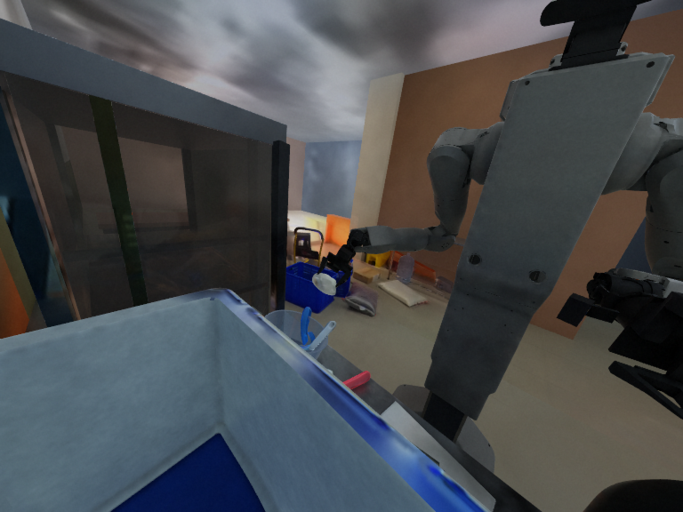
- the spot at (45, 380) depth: 10 inches.
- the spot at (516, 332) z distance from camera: 21 inches.
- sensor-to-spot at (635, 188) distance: 17 inches.
